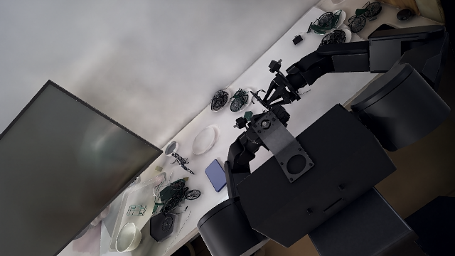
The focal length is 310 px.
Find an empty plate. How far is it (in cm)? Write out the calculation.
Location: (201, 138)
Opposite edges: (195, 153), (212, 128)
Size in the image = √((212 − 195)² + (153 − 128)²) = 30 px
Real size ≈ 14.3 cm
Depth = focal length × real size ÷ size in the image = 310 × 14.3 ÷ 30 = 147.8 cm
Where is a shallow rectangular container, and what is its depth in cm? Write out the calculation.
Location: (145, 197)
Opposite edges: (110, 240), (160, 173)
Size in the image = √((160 − 110)² + (240 − 173)²) = 84 px
Real size ≈ 39.7 cm
Depth = focal length × real size ÷ size in the image = 310 × 39.7 ÷ 84 = 146.5 cm
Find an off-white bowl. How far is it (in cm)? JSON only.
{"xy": [130, 235], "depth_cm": 141.5}
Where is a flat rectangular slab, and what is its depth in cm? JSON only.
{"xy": [217, 173], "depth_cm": 126.6}
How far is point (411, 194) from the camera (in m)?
1.457
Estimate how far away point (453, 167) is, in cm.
140.6
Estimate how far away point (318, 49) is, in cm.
93.9
